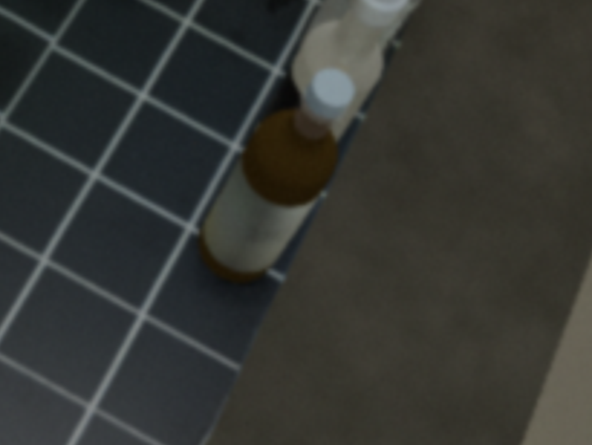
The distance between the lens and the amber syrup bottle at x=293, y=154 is 1.21 meters.
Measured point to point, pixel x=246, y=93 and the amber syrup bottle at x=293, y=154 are 0.28 meters apart.
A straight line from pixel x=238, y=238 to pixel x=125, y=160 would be 0.16 meters long.
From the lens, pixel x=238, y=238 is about 1.32 meters away.
